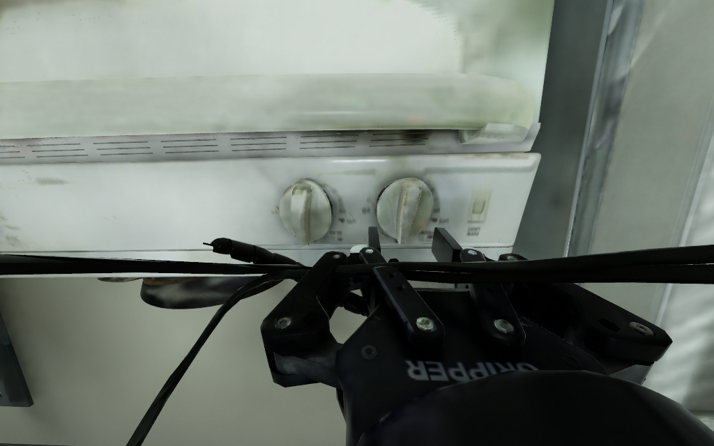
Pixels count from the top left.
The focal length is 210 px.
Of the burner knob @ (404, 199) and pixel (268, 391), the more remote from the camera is pixel (268, 391).
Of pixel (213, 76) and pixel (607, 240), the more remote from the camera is pixel (607, 240).
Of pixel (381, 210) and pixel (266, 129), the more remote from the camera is pixel (381, 210).
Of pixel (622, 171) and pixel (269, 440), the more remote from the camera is pixel (269, 440).
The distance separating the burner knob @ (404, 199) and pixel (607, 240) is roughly 16.1cm.
